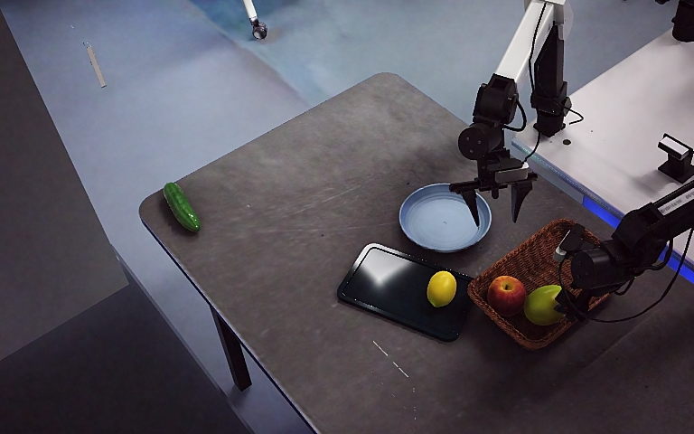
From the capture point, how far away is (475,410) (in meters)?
1.501

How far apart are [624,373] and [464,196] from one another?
44.1 cm

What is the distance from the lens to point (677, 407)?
4.844 feet

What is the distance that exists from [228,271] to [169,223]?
0.208 m

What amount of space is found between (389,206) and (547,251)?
366 mm

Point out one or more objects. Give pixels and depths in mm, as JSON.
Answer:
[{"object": "green vegetable", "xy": [170, 190], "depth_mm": 1881}, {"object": "yellow lemon", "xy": [445, 283], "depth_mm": 1621}]

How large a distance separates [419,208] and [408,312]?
28.5 centimetres

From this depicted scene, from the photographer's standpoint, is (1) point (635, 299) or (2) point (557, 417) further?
(1) point (635, 299)

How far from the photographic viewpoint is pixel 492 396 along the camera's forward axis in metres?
1.517

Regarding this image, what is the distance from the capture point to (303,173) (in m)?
1.944

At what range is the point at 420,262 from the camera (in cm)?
172.8

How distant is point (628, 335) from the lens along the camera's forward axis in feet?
5.195

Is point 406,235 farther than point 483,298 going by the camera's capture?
Yes

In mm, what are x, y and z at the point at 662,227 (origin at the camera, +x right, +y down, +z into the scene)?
(491, 16, 1284)

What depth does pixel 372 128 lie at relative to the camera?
203.2 cm

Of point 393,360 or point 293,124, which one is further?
point 293,124

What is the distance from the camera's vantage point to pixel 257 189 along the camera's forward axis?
1.918 m

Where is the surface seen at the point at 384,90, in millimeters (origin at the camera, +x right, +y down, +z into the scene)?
(97, -325, 2127)
